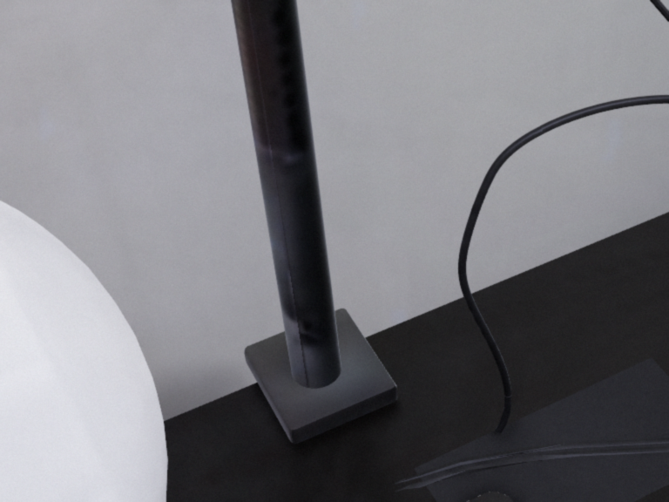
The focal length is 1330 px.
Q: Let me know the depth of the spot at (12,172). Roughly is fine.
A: approximately 117 cm
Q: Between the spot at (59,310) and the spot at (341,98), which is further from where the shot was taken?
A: the spot at (341,98)
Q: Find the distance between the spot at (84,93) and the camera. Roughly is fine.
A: approximately 115 cm
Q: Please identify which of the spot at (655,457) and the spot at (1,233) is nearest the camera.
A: the spot at (1,233)
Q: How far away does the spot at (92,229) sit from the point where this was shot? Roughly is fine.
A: approximately 125 cm
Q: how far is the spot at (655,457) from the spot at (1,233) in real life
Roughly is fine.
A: approximately 51 cm
